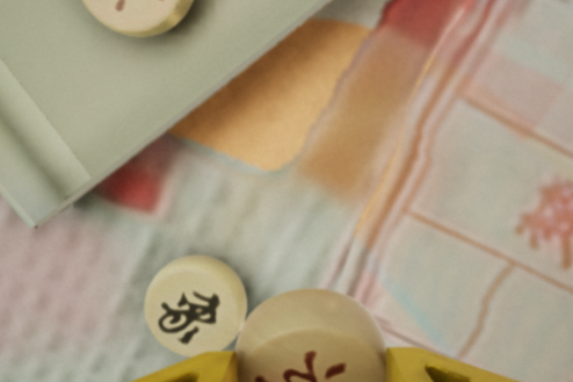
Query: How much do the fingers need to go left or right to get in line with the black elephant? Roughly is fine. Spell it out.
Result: three centimetres to the left
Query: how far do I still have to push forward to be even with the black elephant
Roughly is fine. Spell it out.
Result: four centimetres
